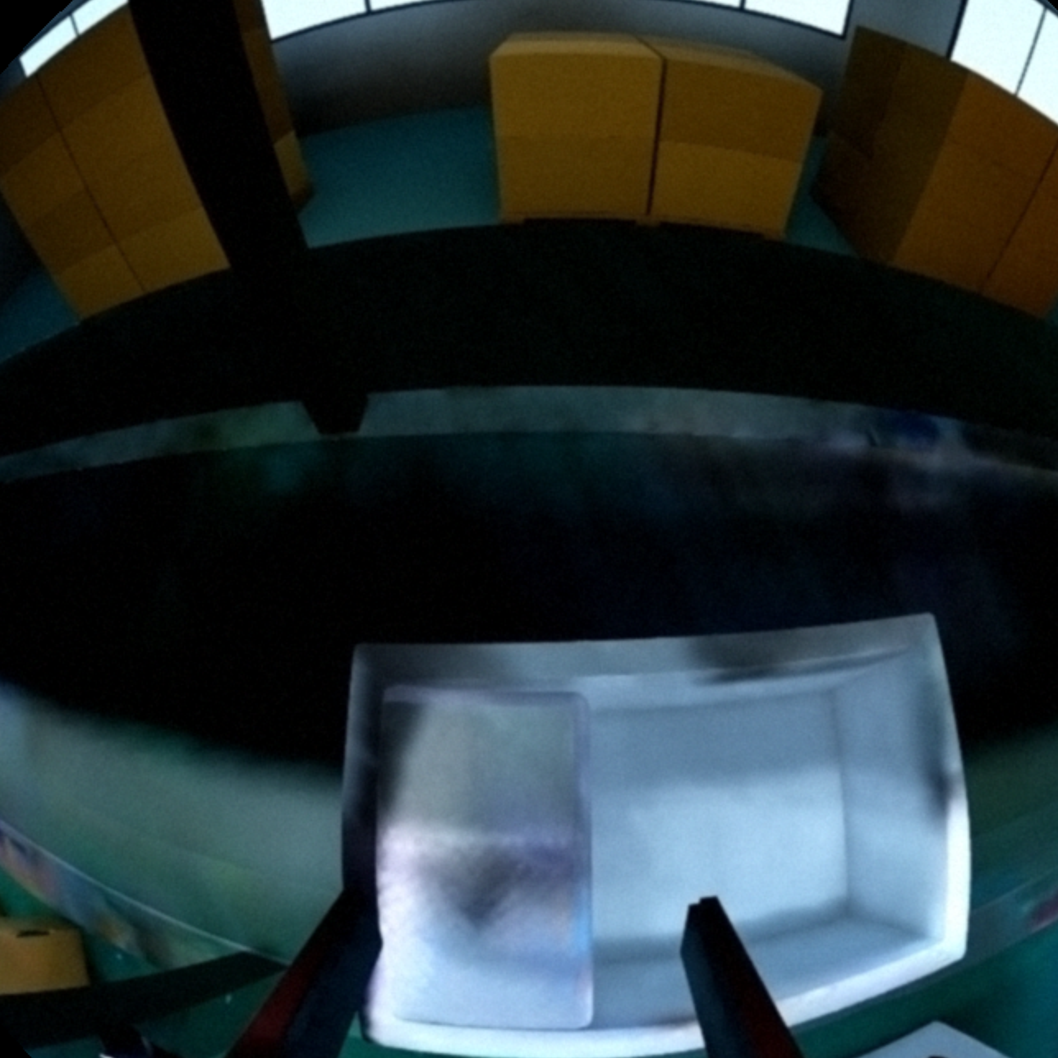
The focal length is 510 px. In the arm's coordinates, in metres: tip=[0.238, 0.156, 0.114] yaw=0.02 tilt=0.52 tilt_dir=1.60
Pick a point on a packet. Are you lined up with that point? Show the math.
Packet: pixel (526, 945)
Where the gripper would land: (539, 871)
Offset right in the picture ≈ -0.005 m
Offset up in the picture ≈ -0.030 m
Picture right, in the arm's axes = (cos(yaw), sin(yaw)) = (cos(0.02), sin(0.02)) = (1.000, 0.020)
Picture up, in the arm's axes = (-sin(yaw), cos(yaw)) = (-0.020, 1.000)
Move = offset right · picture right + offset up · picture up = -0.005 · (1.000, 0.020) + (-0.030) · (-0.020, 1.000) = (-0.004, -0.030) m
Target = tip + move = (0.238, 0.156) + (-0.004, -0.030) = (0.234, 0.126) m
Distance to move = √((-0.004)² + (-0.030)²) = 0.030 m
Lined up (within 0.02 m)? 0.030 ≥ 0.02, so no
